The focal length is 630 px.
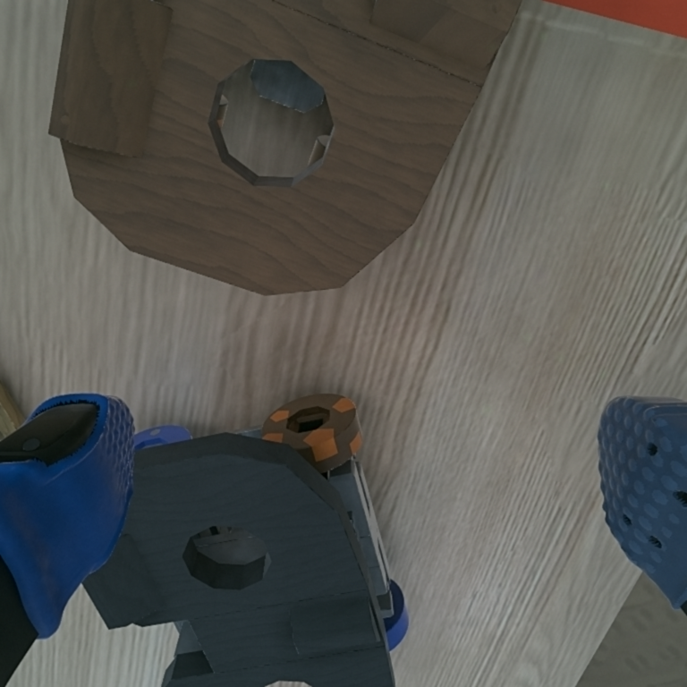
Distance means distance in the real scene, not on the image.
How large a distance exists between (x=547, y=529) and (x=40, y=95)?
0.811ft

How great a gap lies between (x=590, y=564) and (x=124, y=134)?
10.03 inches

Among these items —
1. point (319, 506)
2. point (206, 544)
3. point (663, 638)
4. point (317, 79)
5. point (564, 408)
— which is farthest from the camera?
point (663, 638)

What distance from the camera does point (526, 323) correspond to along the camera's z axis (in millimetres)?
222

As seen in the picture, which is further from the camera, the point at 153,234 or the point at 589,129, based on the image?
the point at 589,129

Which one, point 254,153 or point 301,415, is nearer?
point 254,153

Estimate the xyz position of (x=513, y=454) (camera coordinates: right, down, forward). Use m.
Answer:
(0.067, 0.044, 0.248)

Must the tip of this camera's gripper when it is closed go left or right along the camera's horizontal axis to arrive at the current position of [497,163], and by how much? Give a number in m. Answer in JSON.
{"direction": "right", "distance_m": 0.045}

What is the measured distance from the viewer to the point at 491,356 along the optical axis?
0.228m

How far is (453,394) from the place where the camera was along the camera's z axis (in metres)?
0.235

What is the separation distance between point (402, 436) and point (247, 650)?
0.305 ft

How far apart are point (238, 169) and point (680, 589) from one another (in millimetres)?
114

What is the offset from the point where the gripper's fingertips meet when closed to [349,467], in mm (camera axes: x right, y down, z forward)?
(-2, 29, 98)

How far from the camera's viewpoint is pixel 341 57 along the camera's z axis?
0.124 metres

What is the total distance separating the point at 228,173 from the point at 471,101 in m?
0.053

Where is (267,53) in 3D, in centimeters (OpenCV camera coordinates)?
(-1.5, -5.7, 12.4)

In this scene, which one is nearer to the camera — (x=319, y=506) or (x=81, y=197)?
(x=81, y=197)

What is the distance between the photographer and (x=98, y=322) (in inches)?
8.70

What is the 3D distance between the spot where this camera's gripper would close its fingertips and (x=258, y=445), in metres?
0.070

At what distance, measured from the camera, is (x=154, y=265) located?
0.211 m

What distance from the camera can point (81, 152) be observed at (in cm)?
13.2

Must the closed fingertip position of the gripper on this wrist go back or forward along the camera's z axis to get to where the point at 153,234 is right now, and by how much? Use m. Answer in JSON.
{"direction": "forward", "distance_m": 0.029}

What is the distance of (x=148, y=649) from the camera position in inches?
11.73

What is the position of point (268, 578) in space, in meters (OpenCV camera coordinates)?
(-0.022, 0.071, 0.188)

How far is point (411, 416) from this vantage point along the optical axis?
0.786 ft

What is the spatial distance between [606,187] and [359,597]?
0.151m

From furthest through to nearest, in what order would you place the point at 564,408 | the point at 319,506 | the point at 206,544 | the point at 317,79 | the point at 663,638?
1. the point at 663,638
2. the point at 564,408
3. the point at 206,544
4. the point at 319,506
5. the point at 317,79
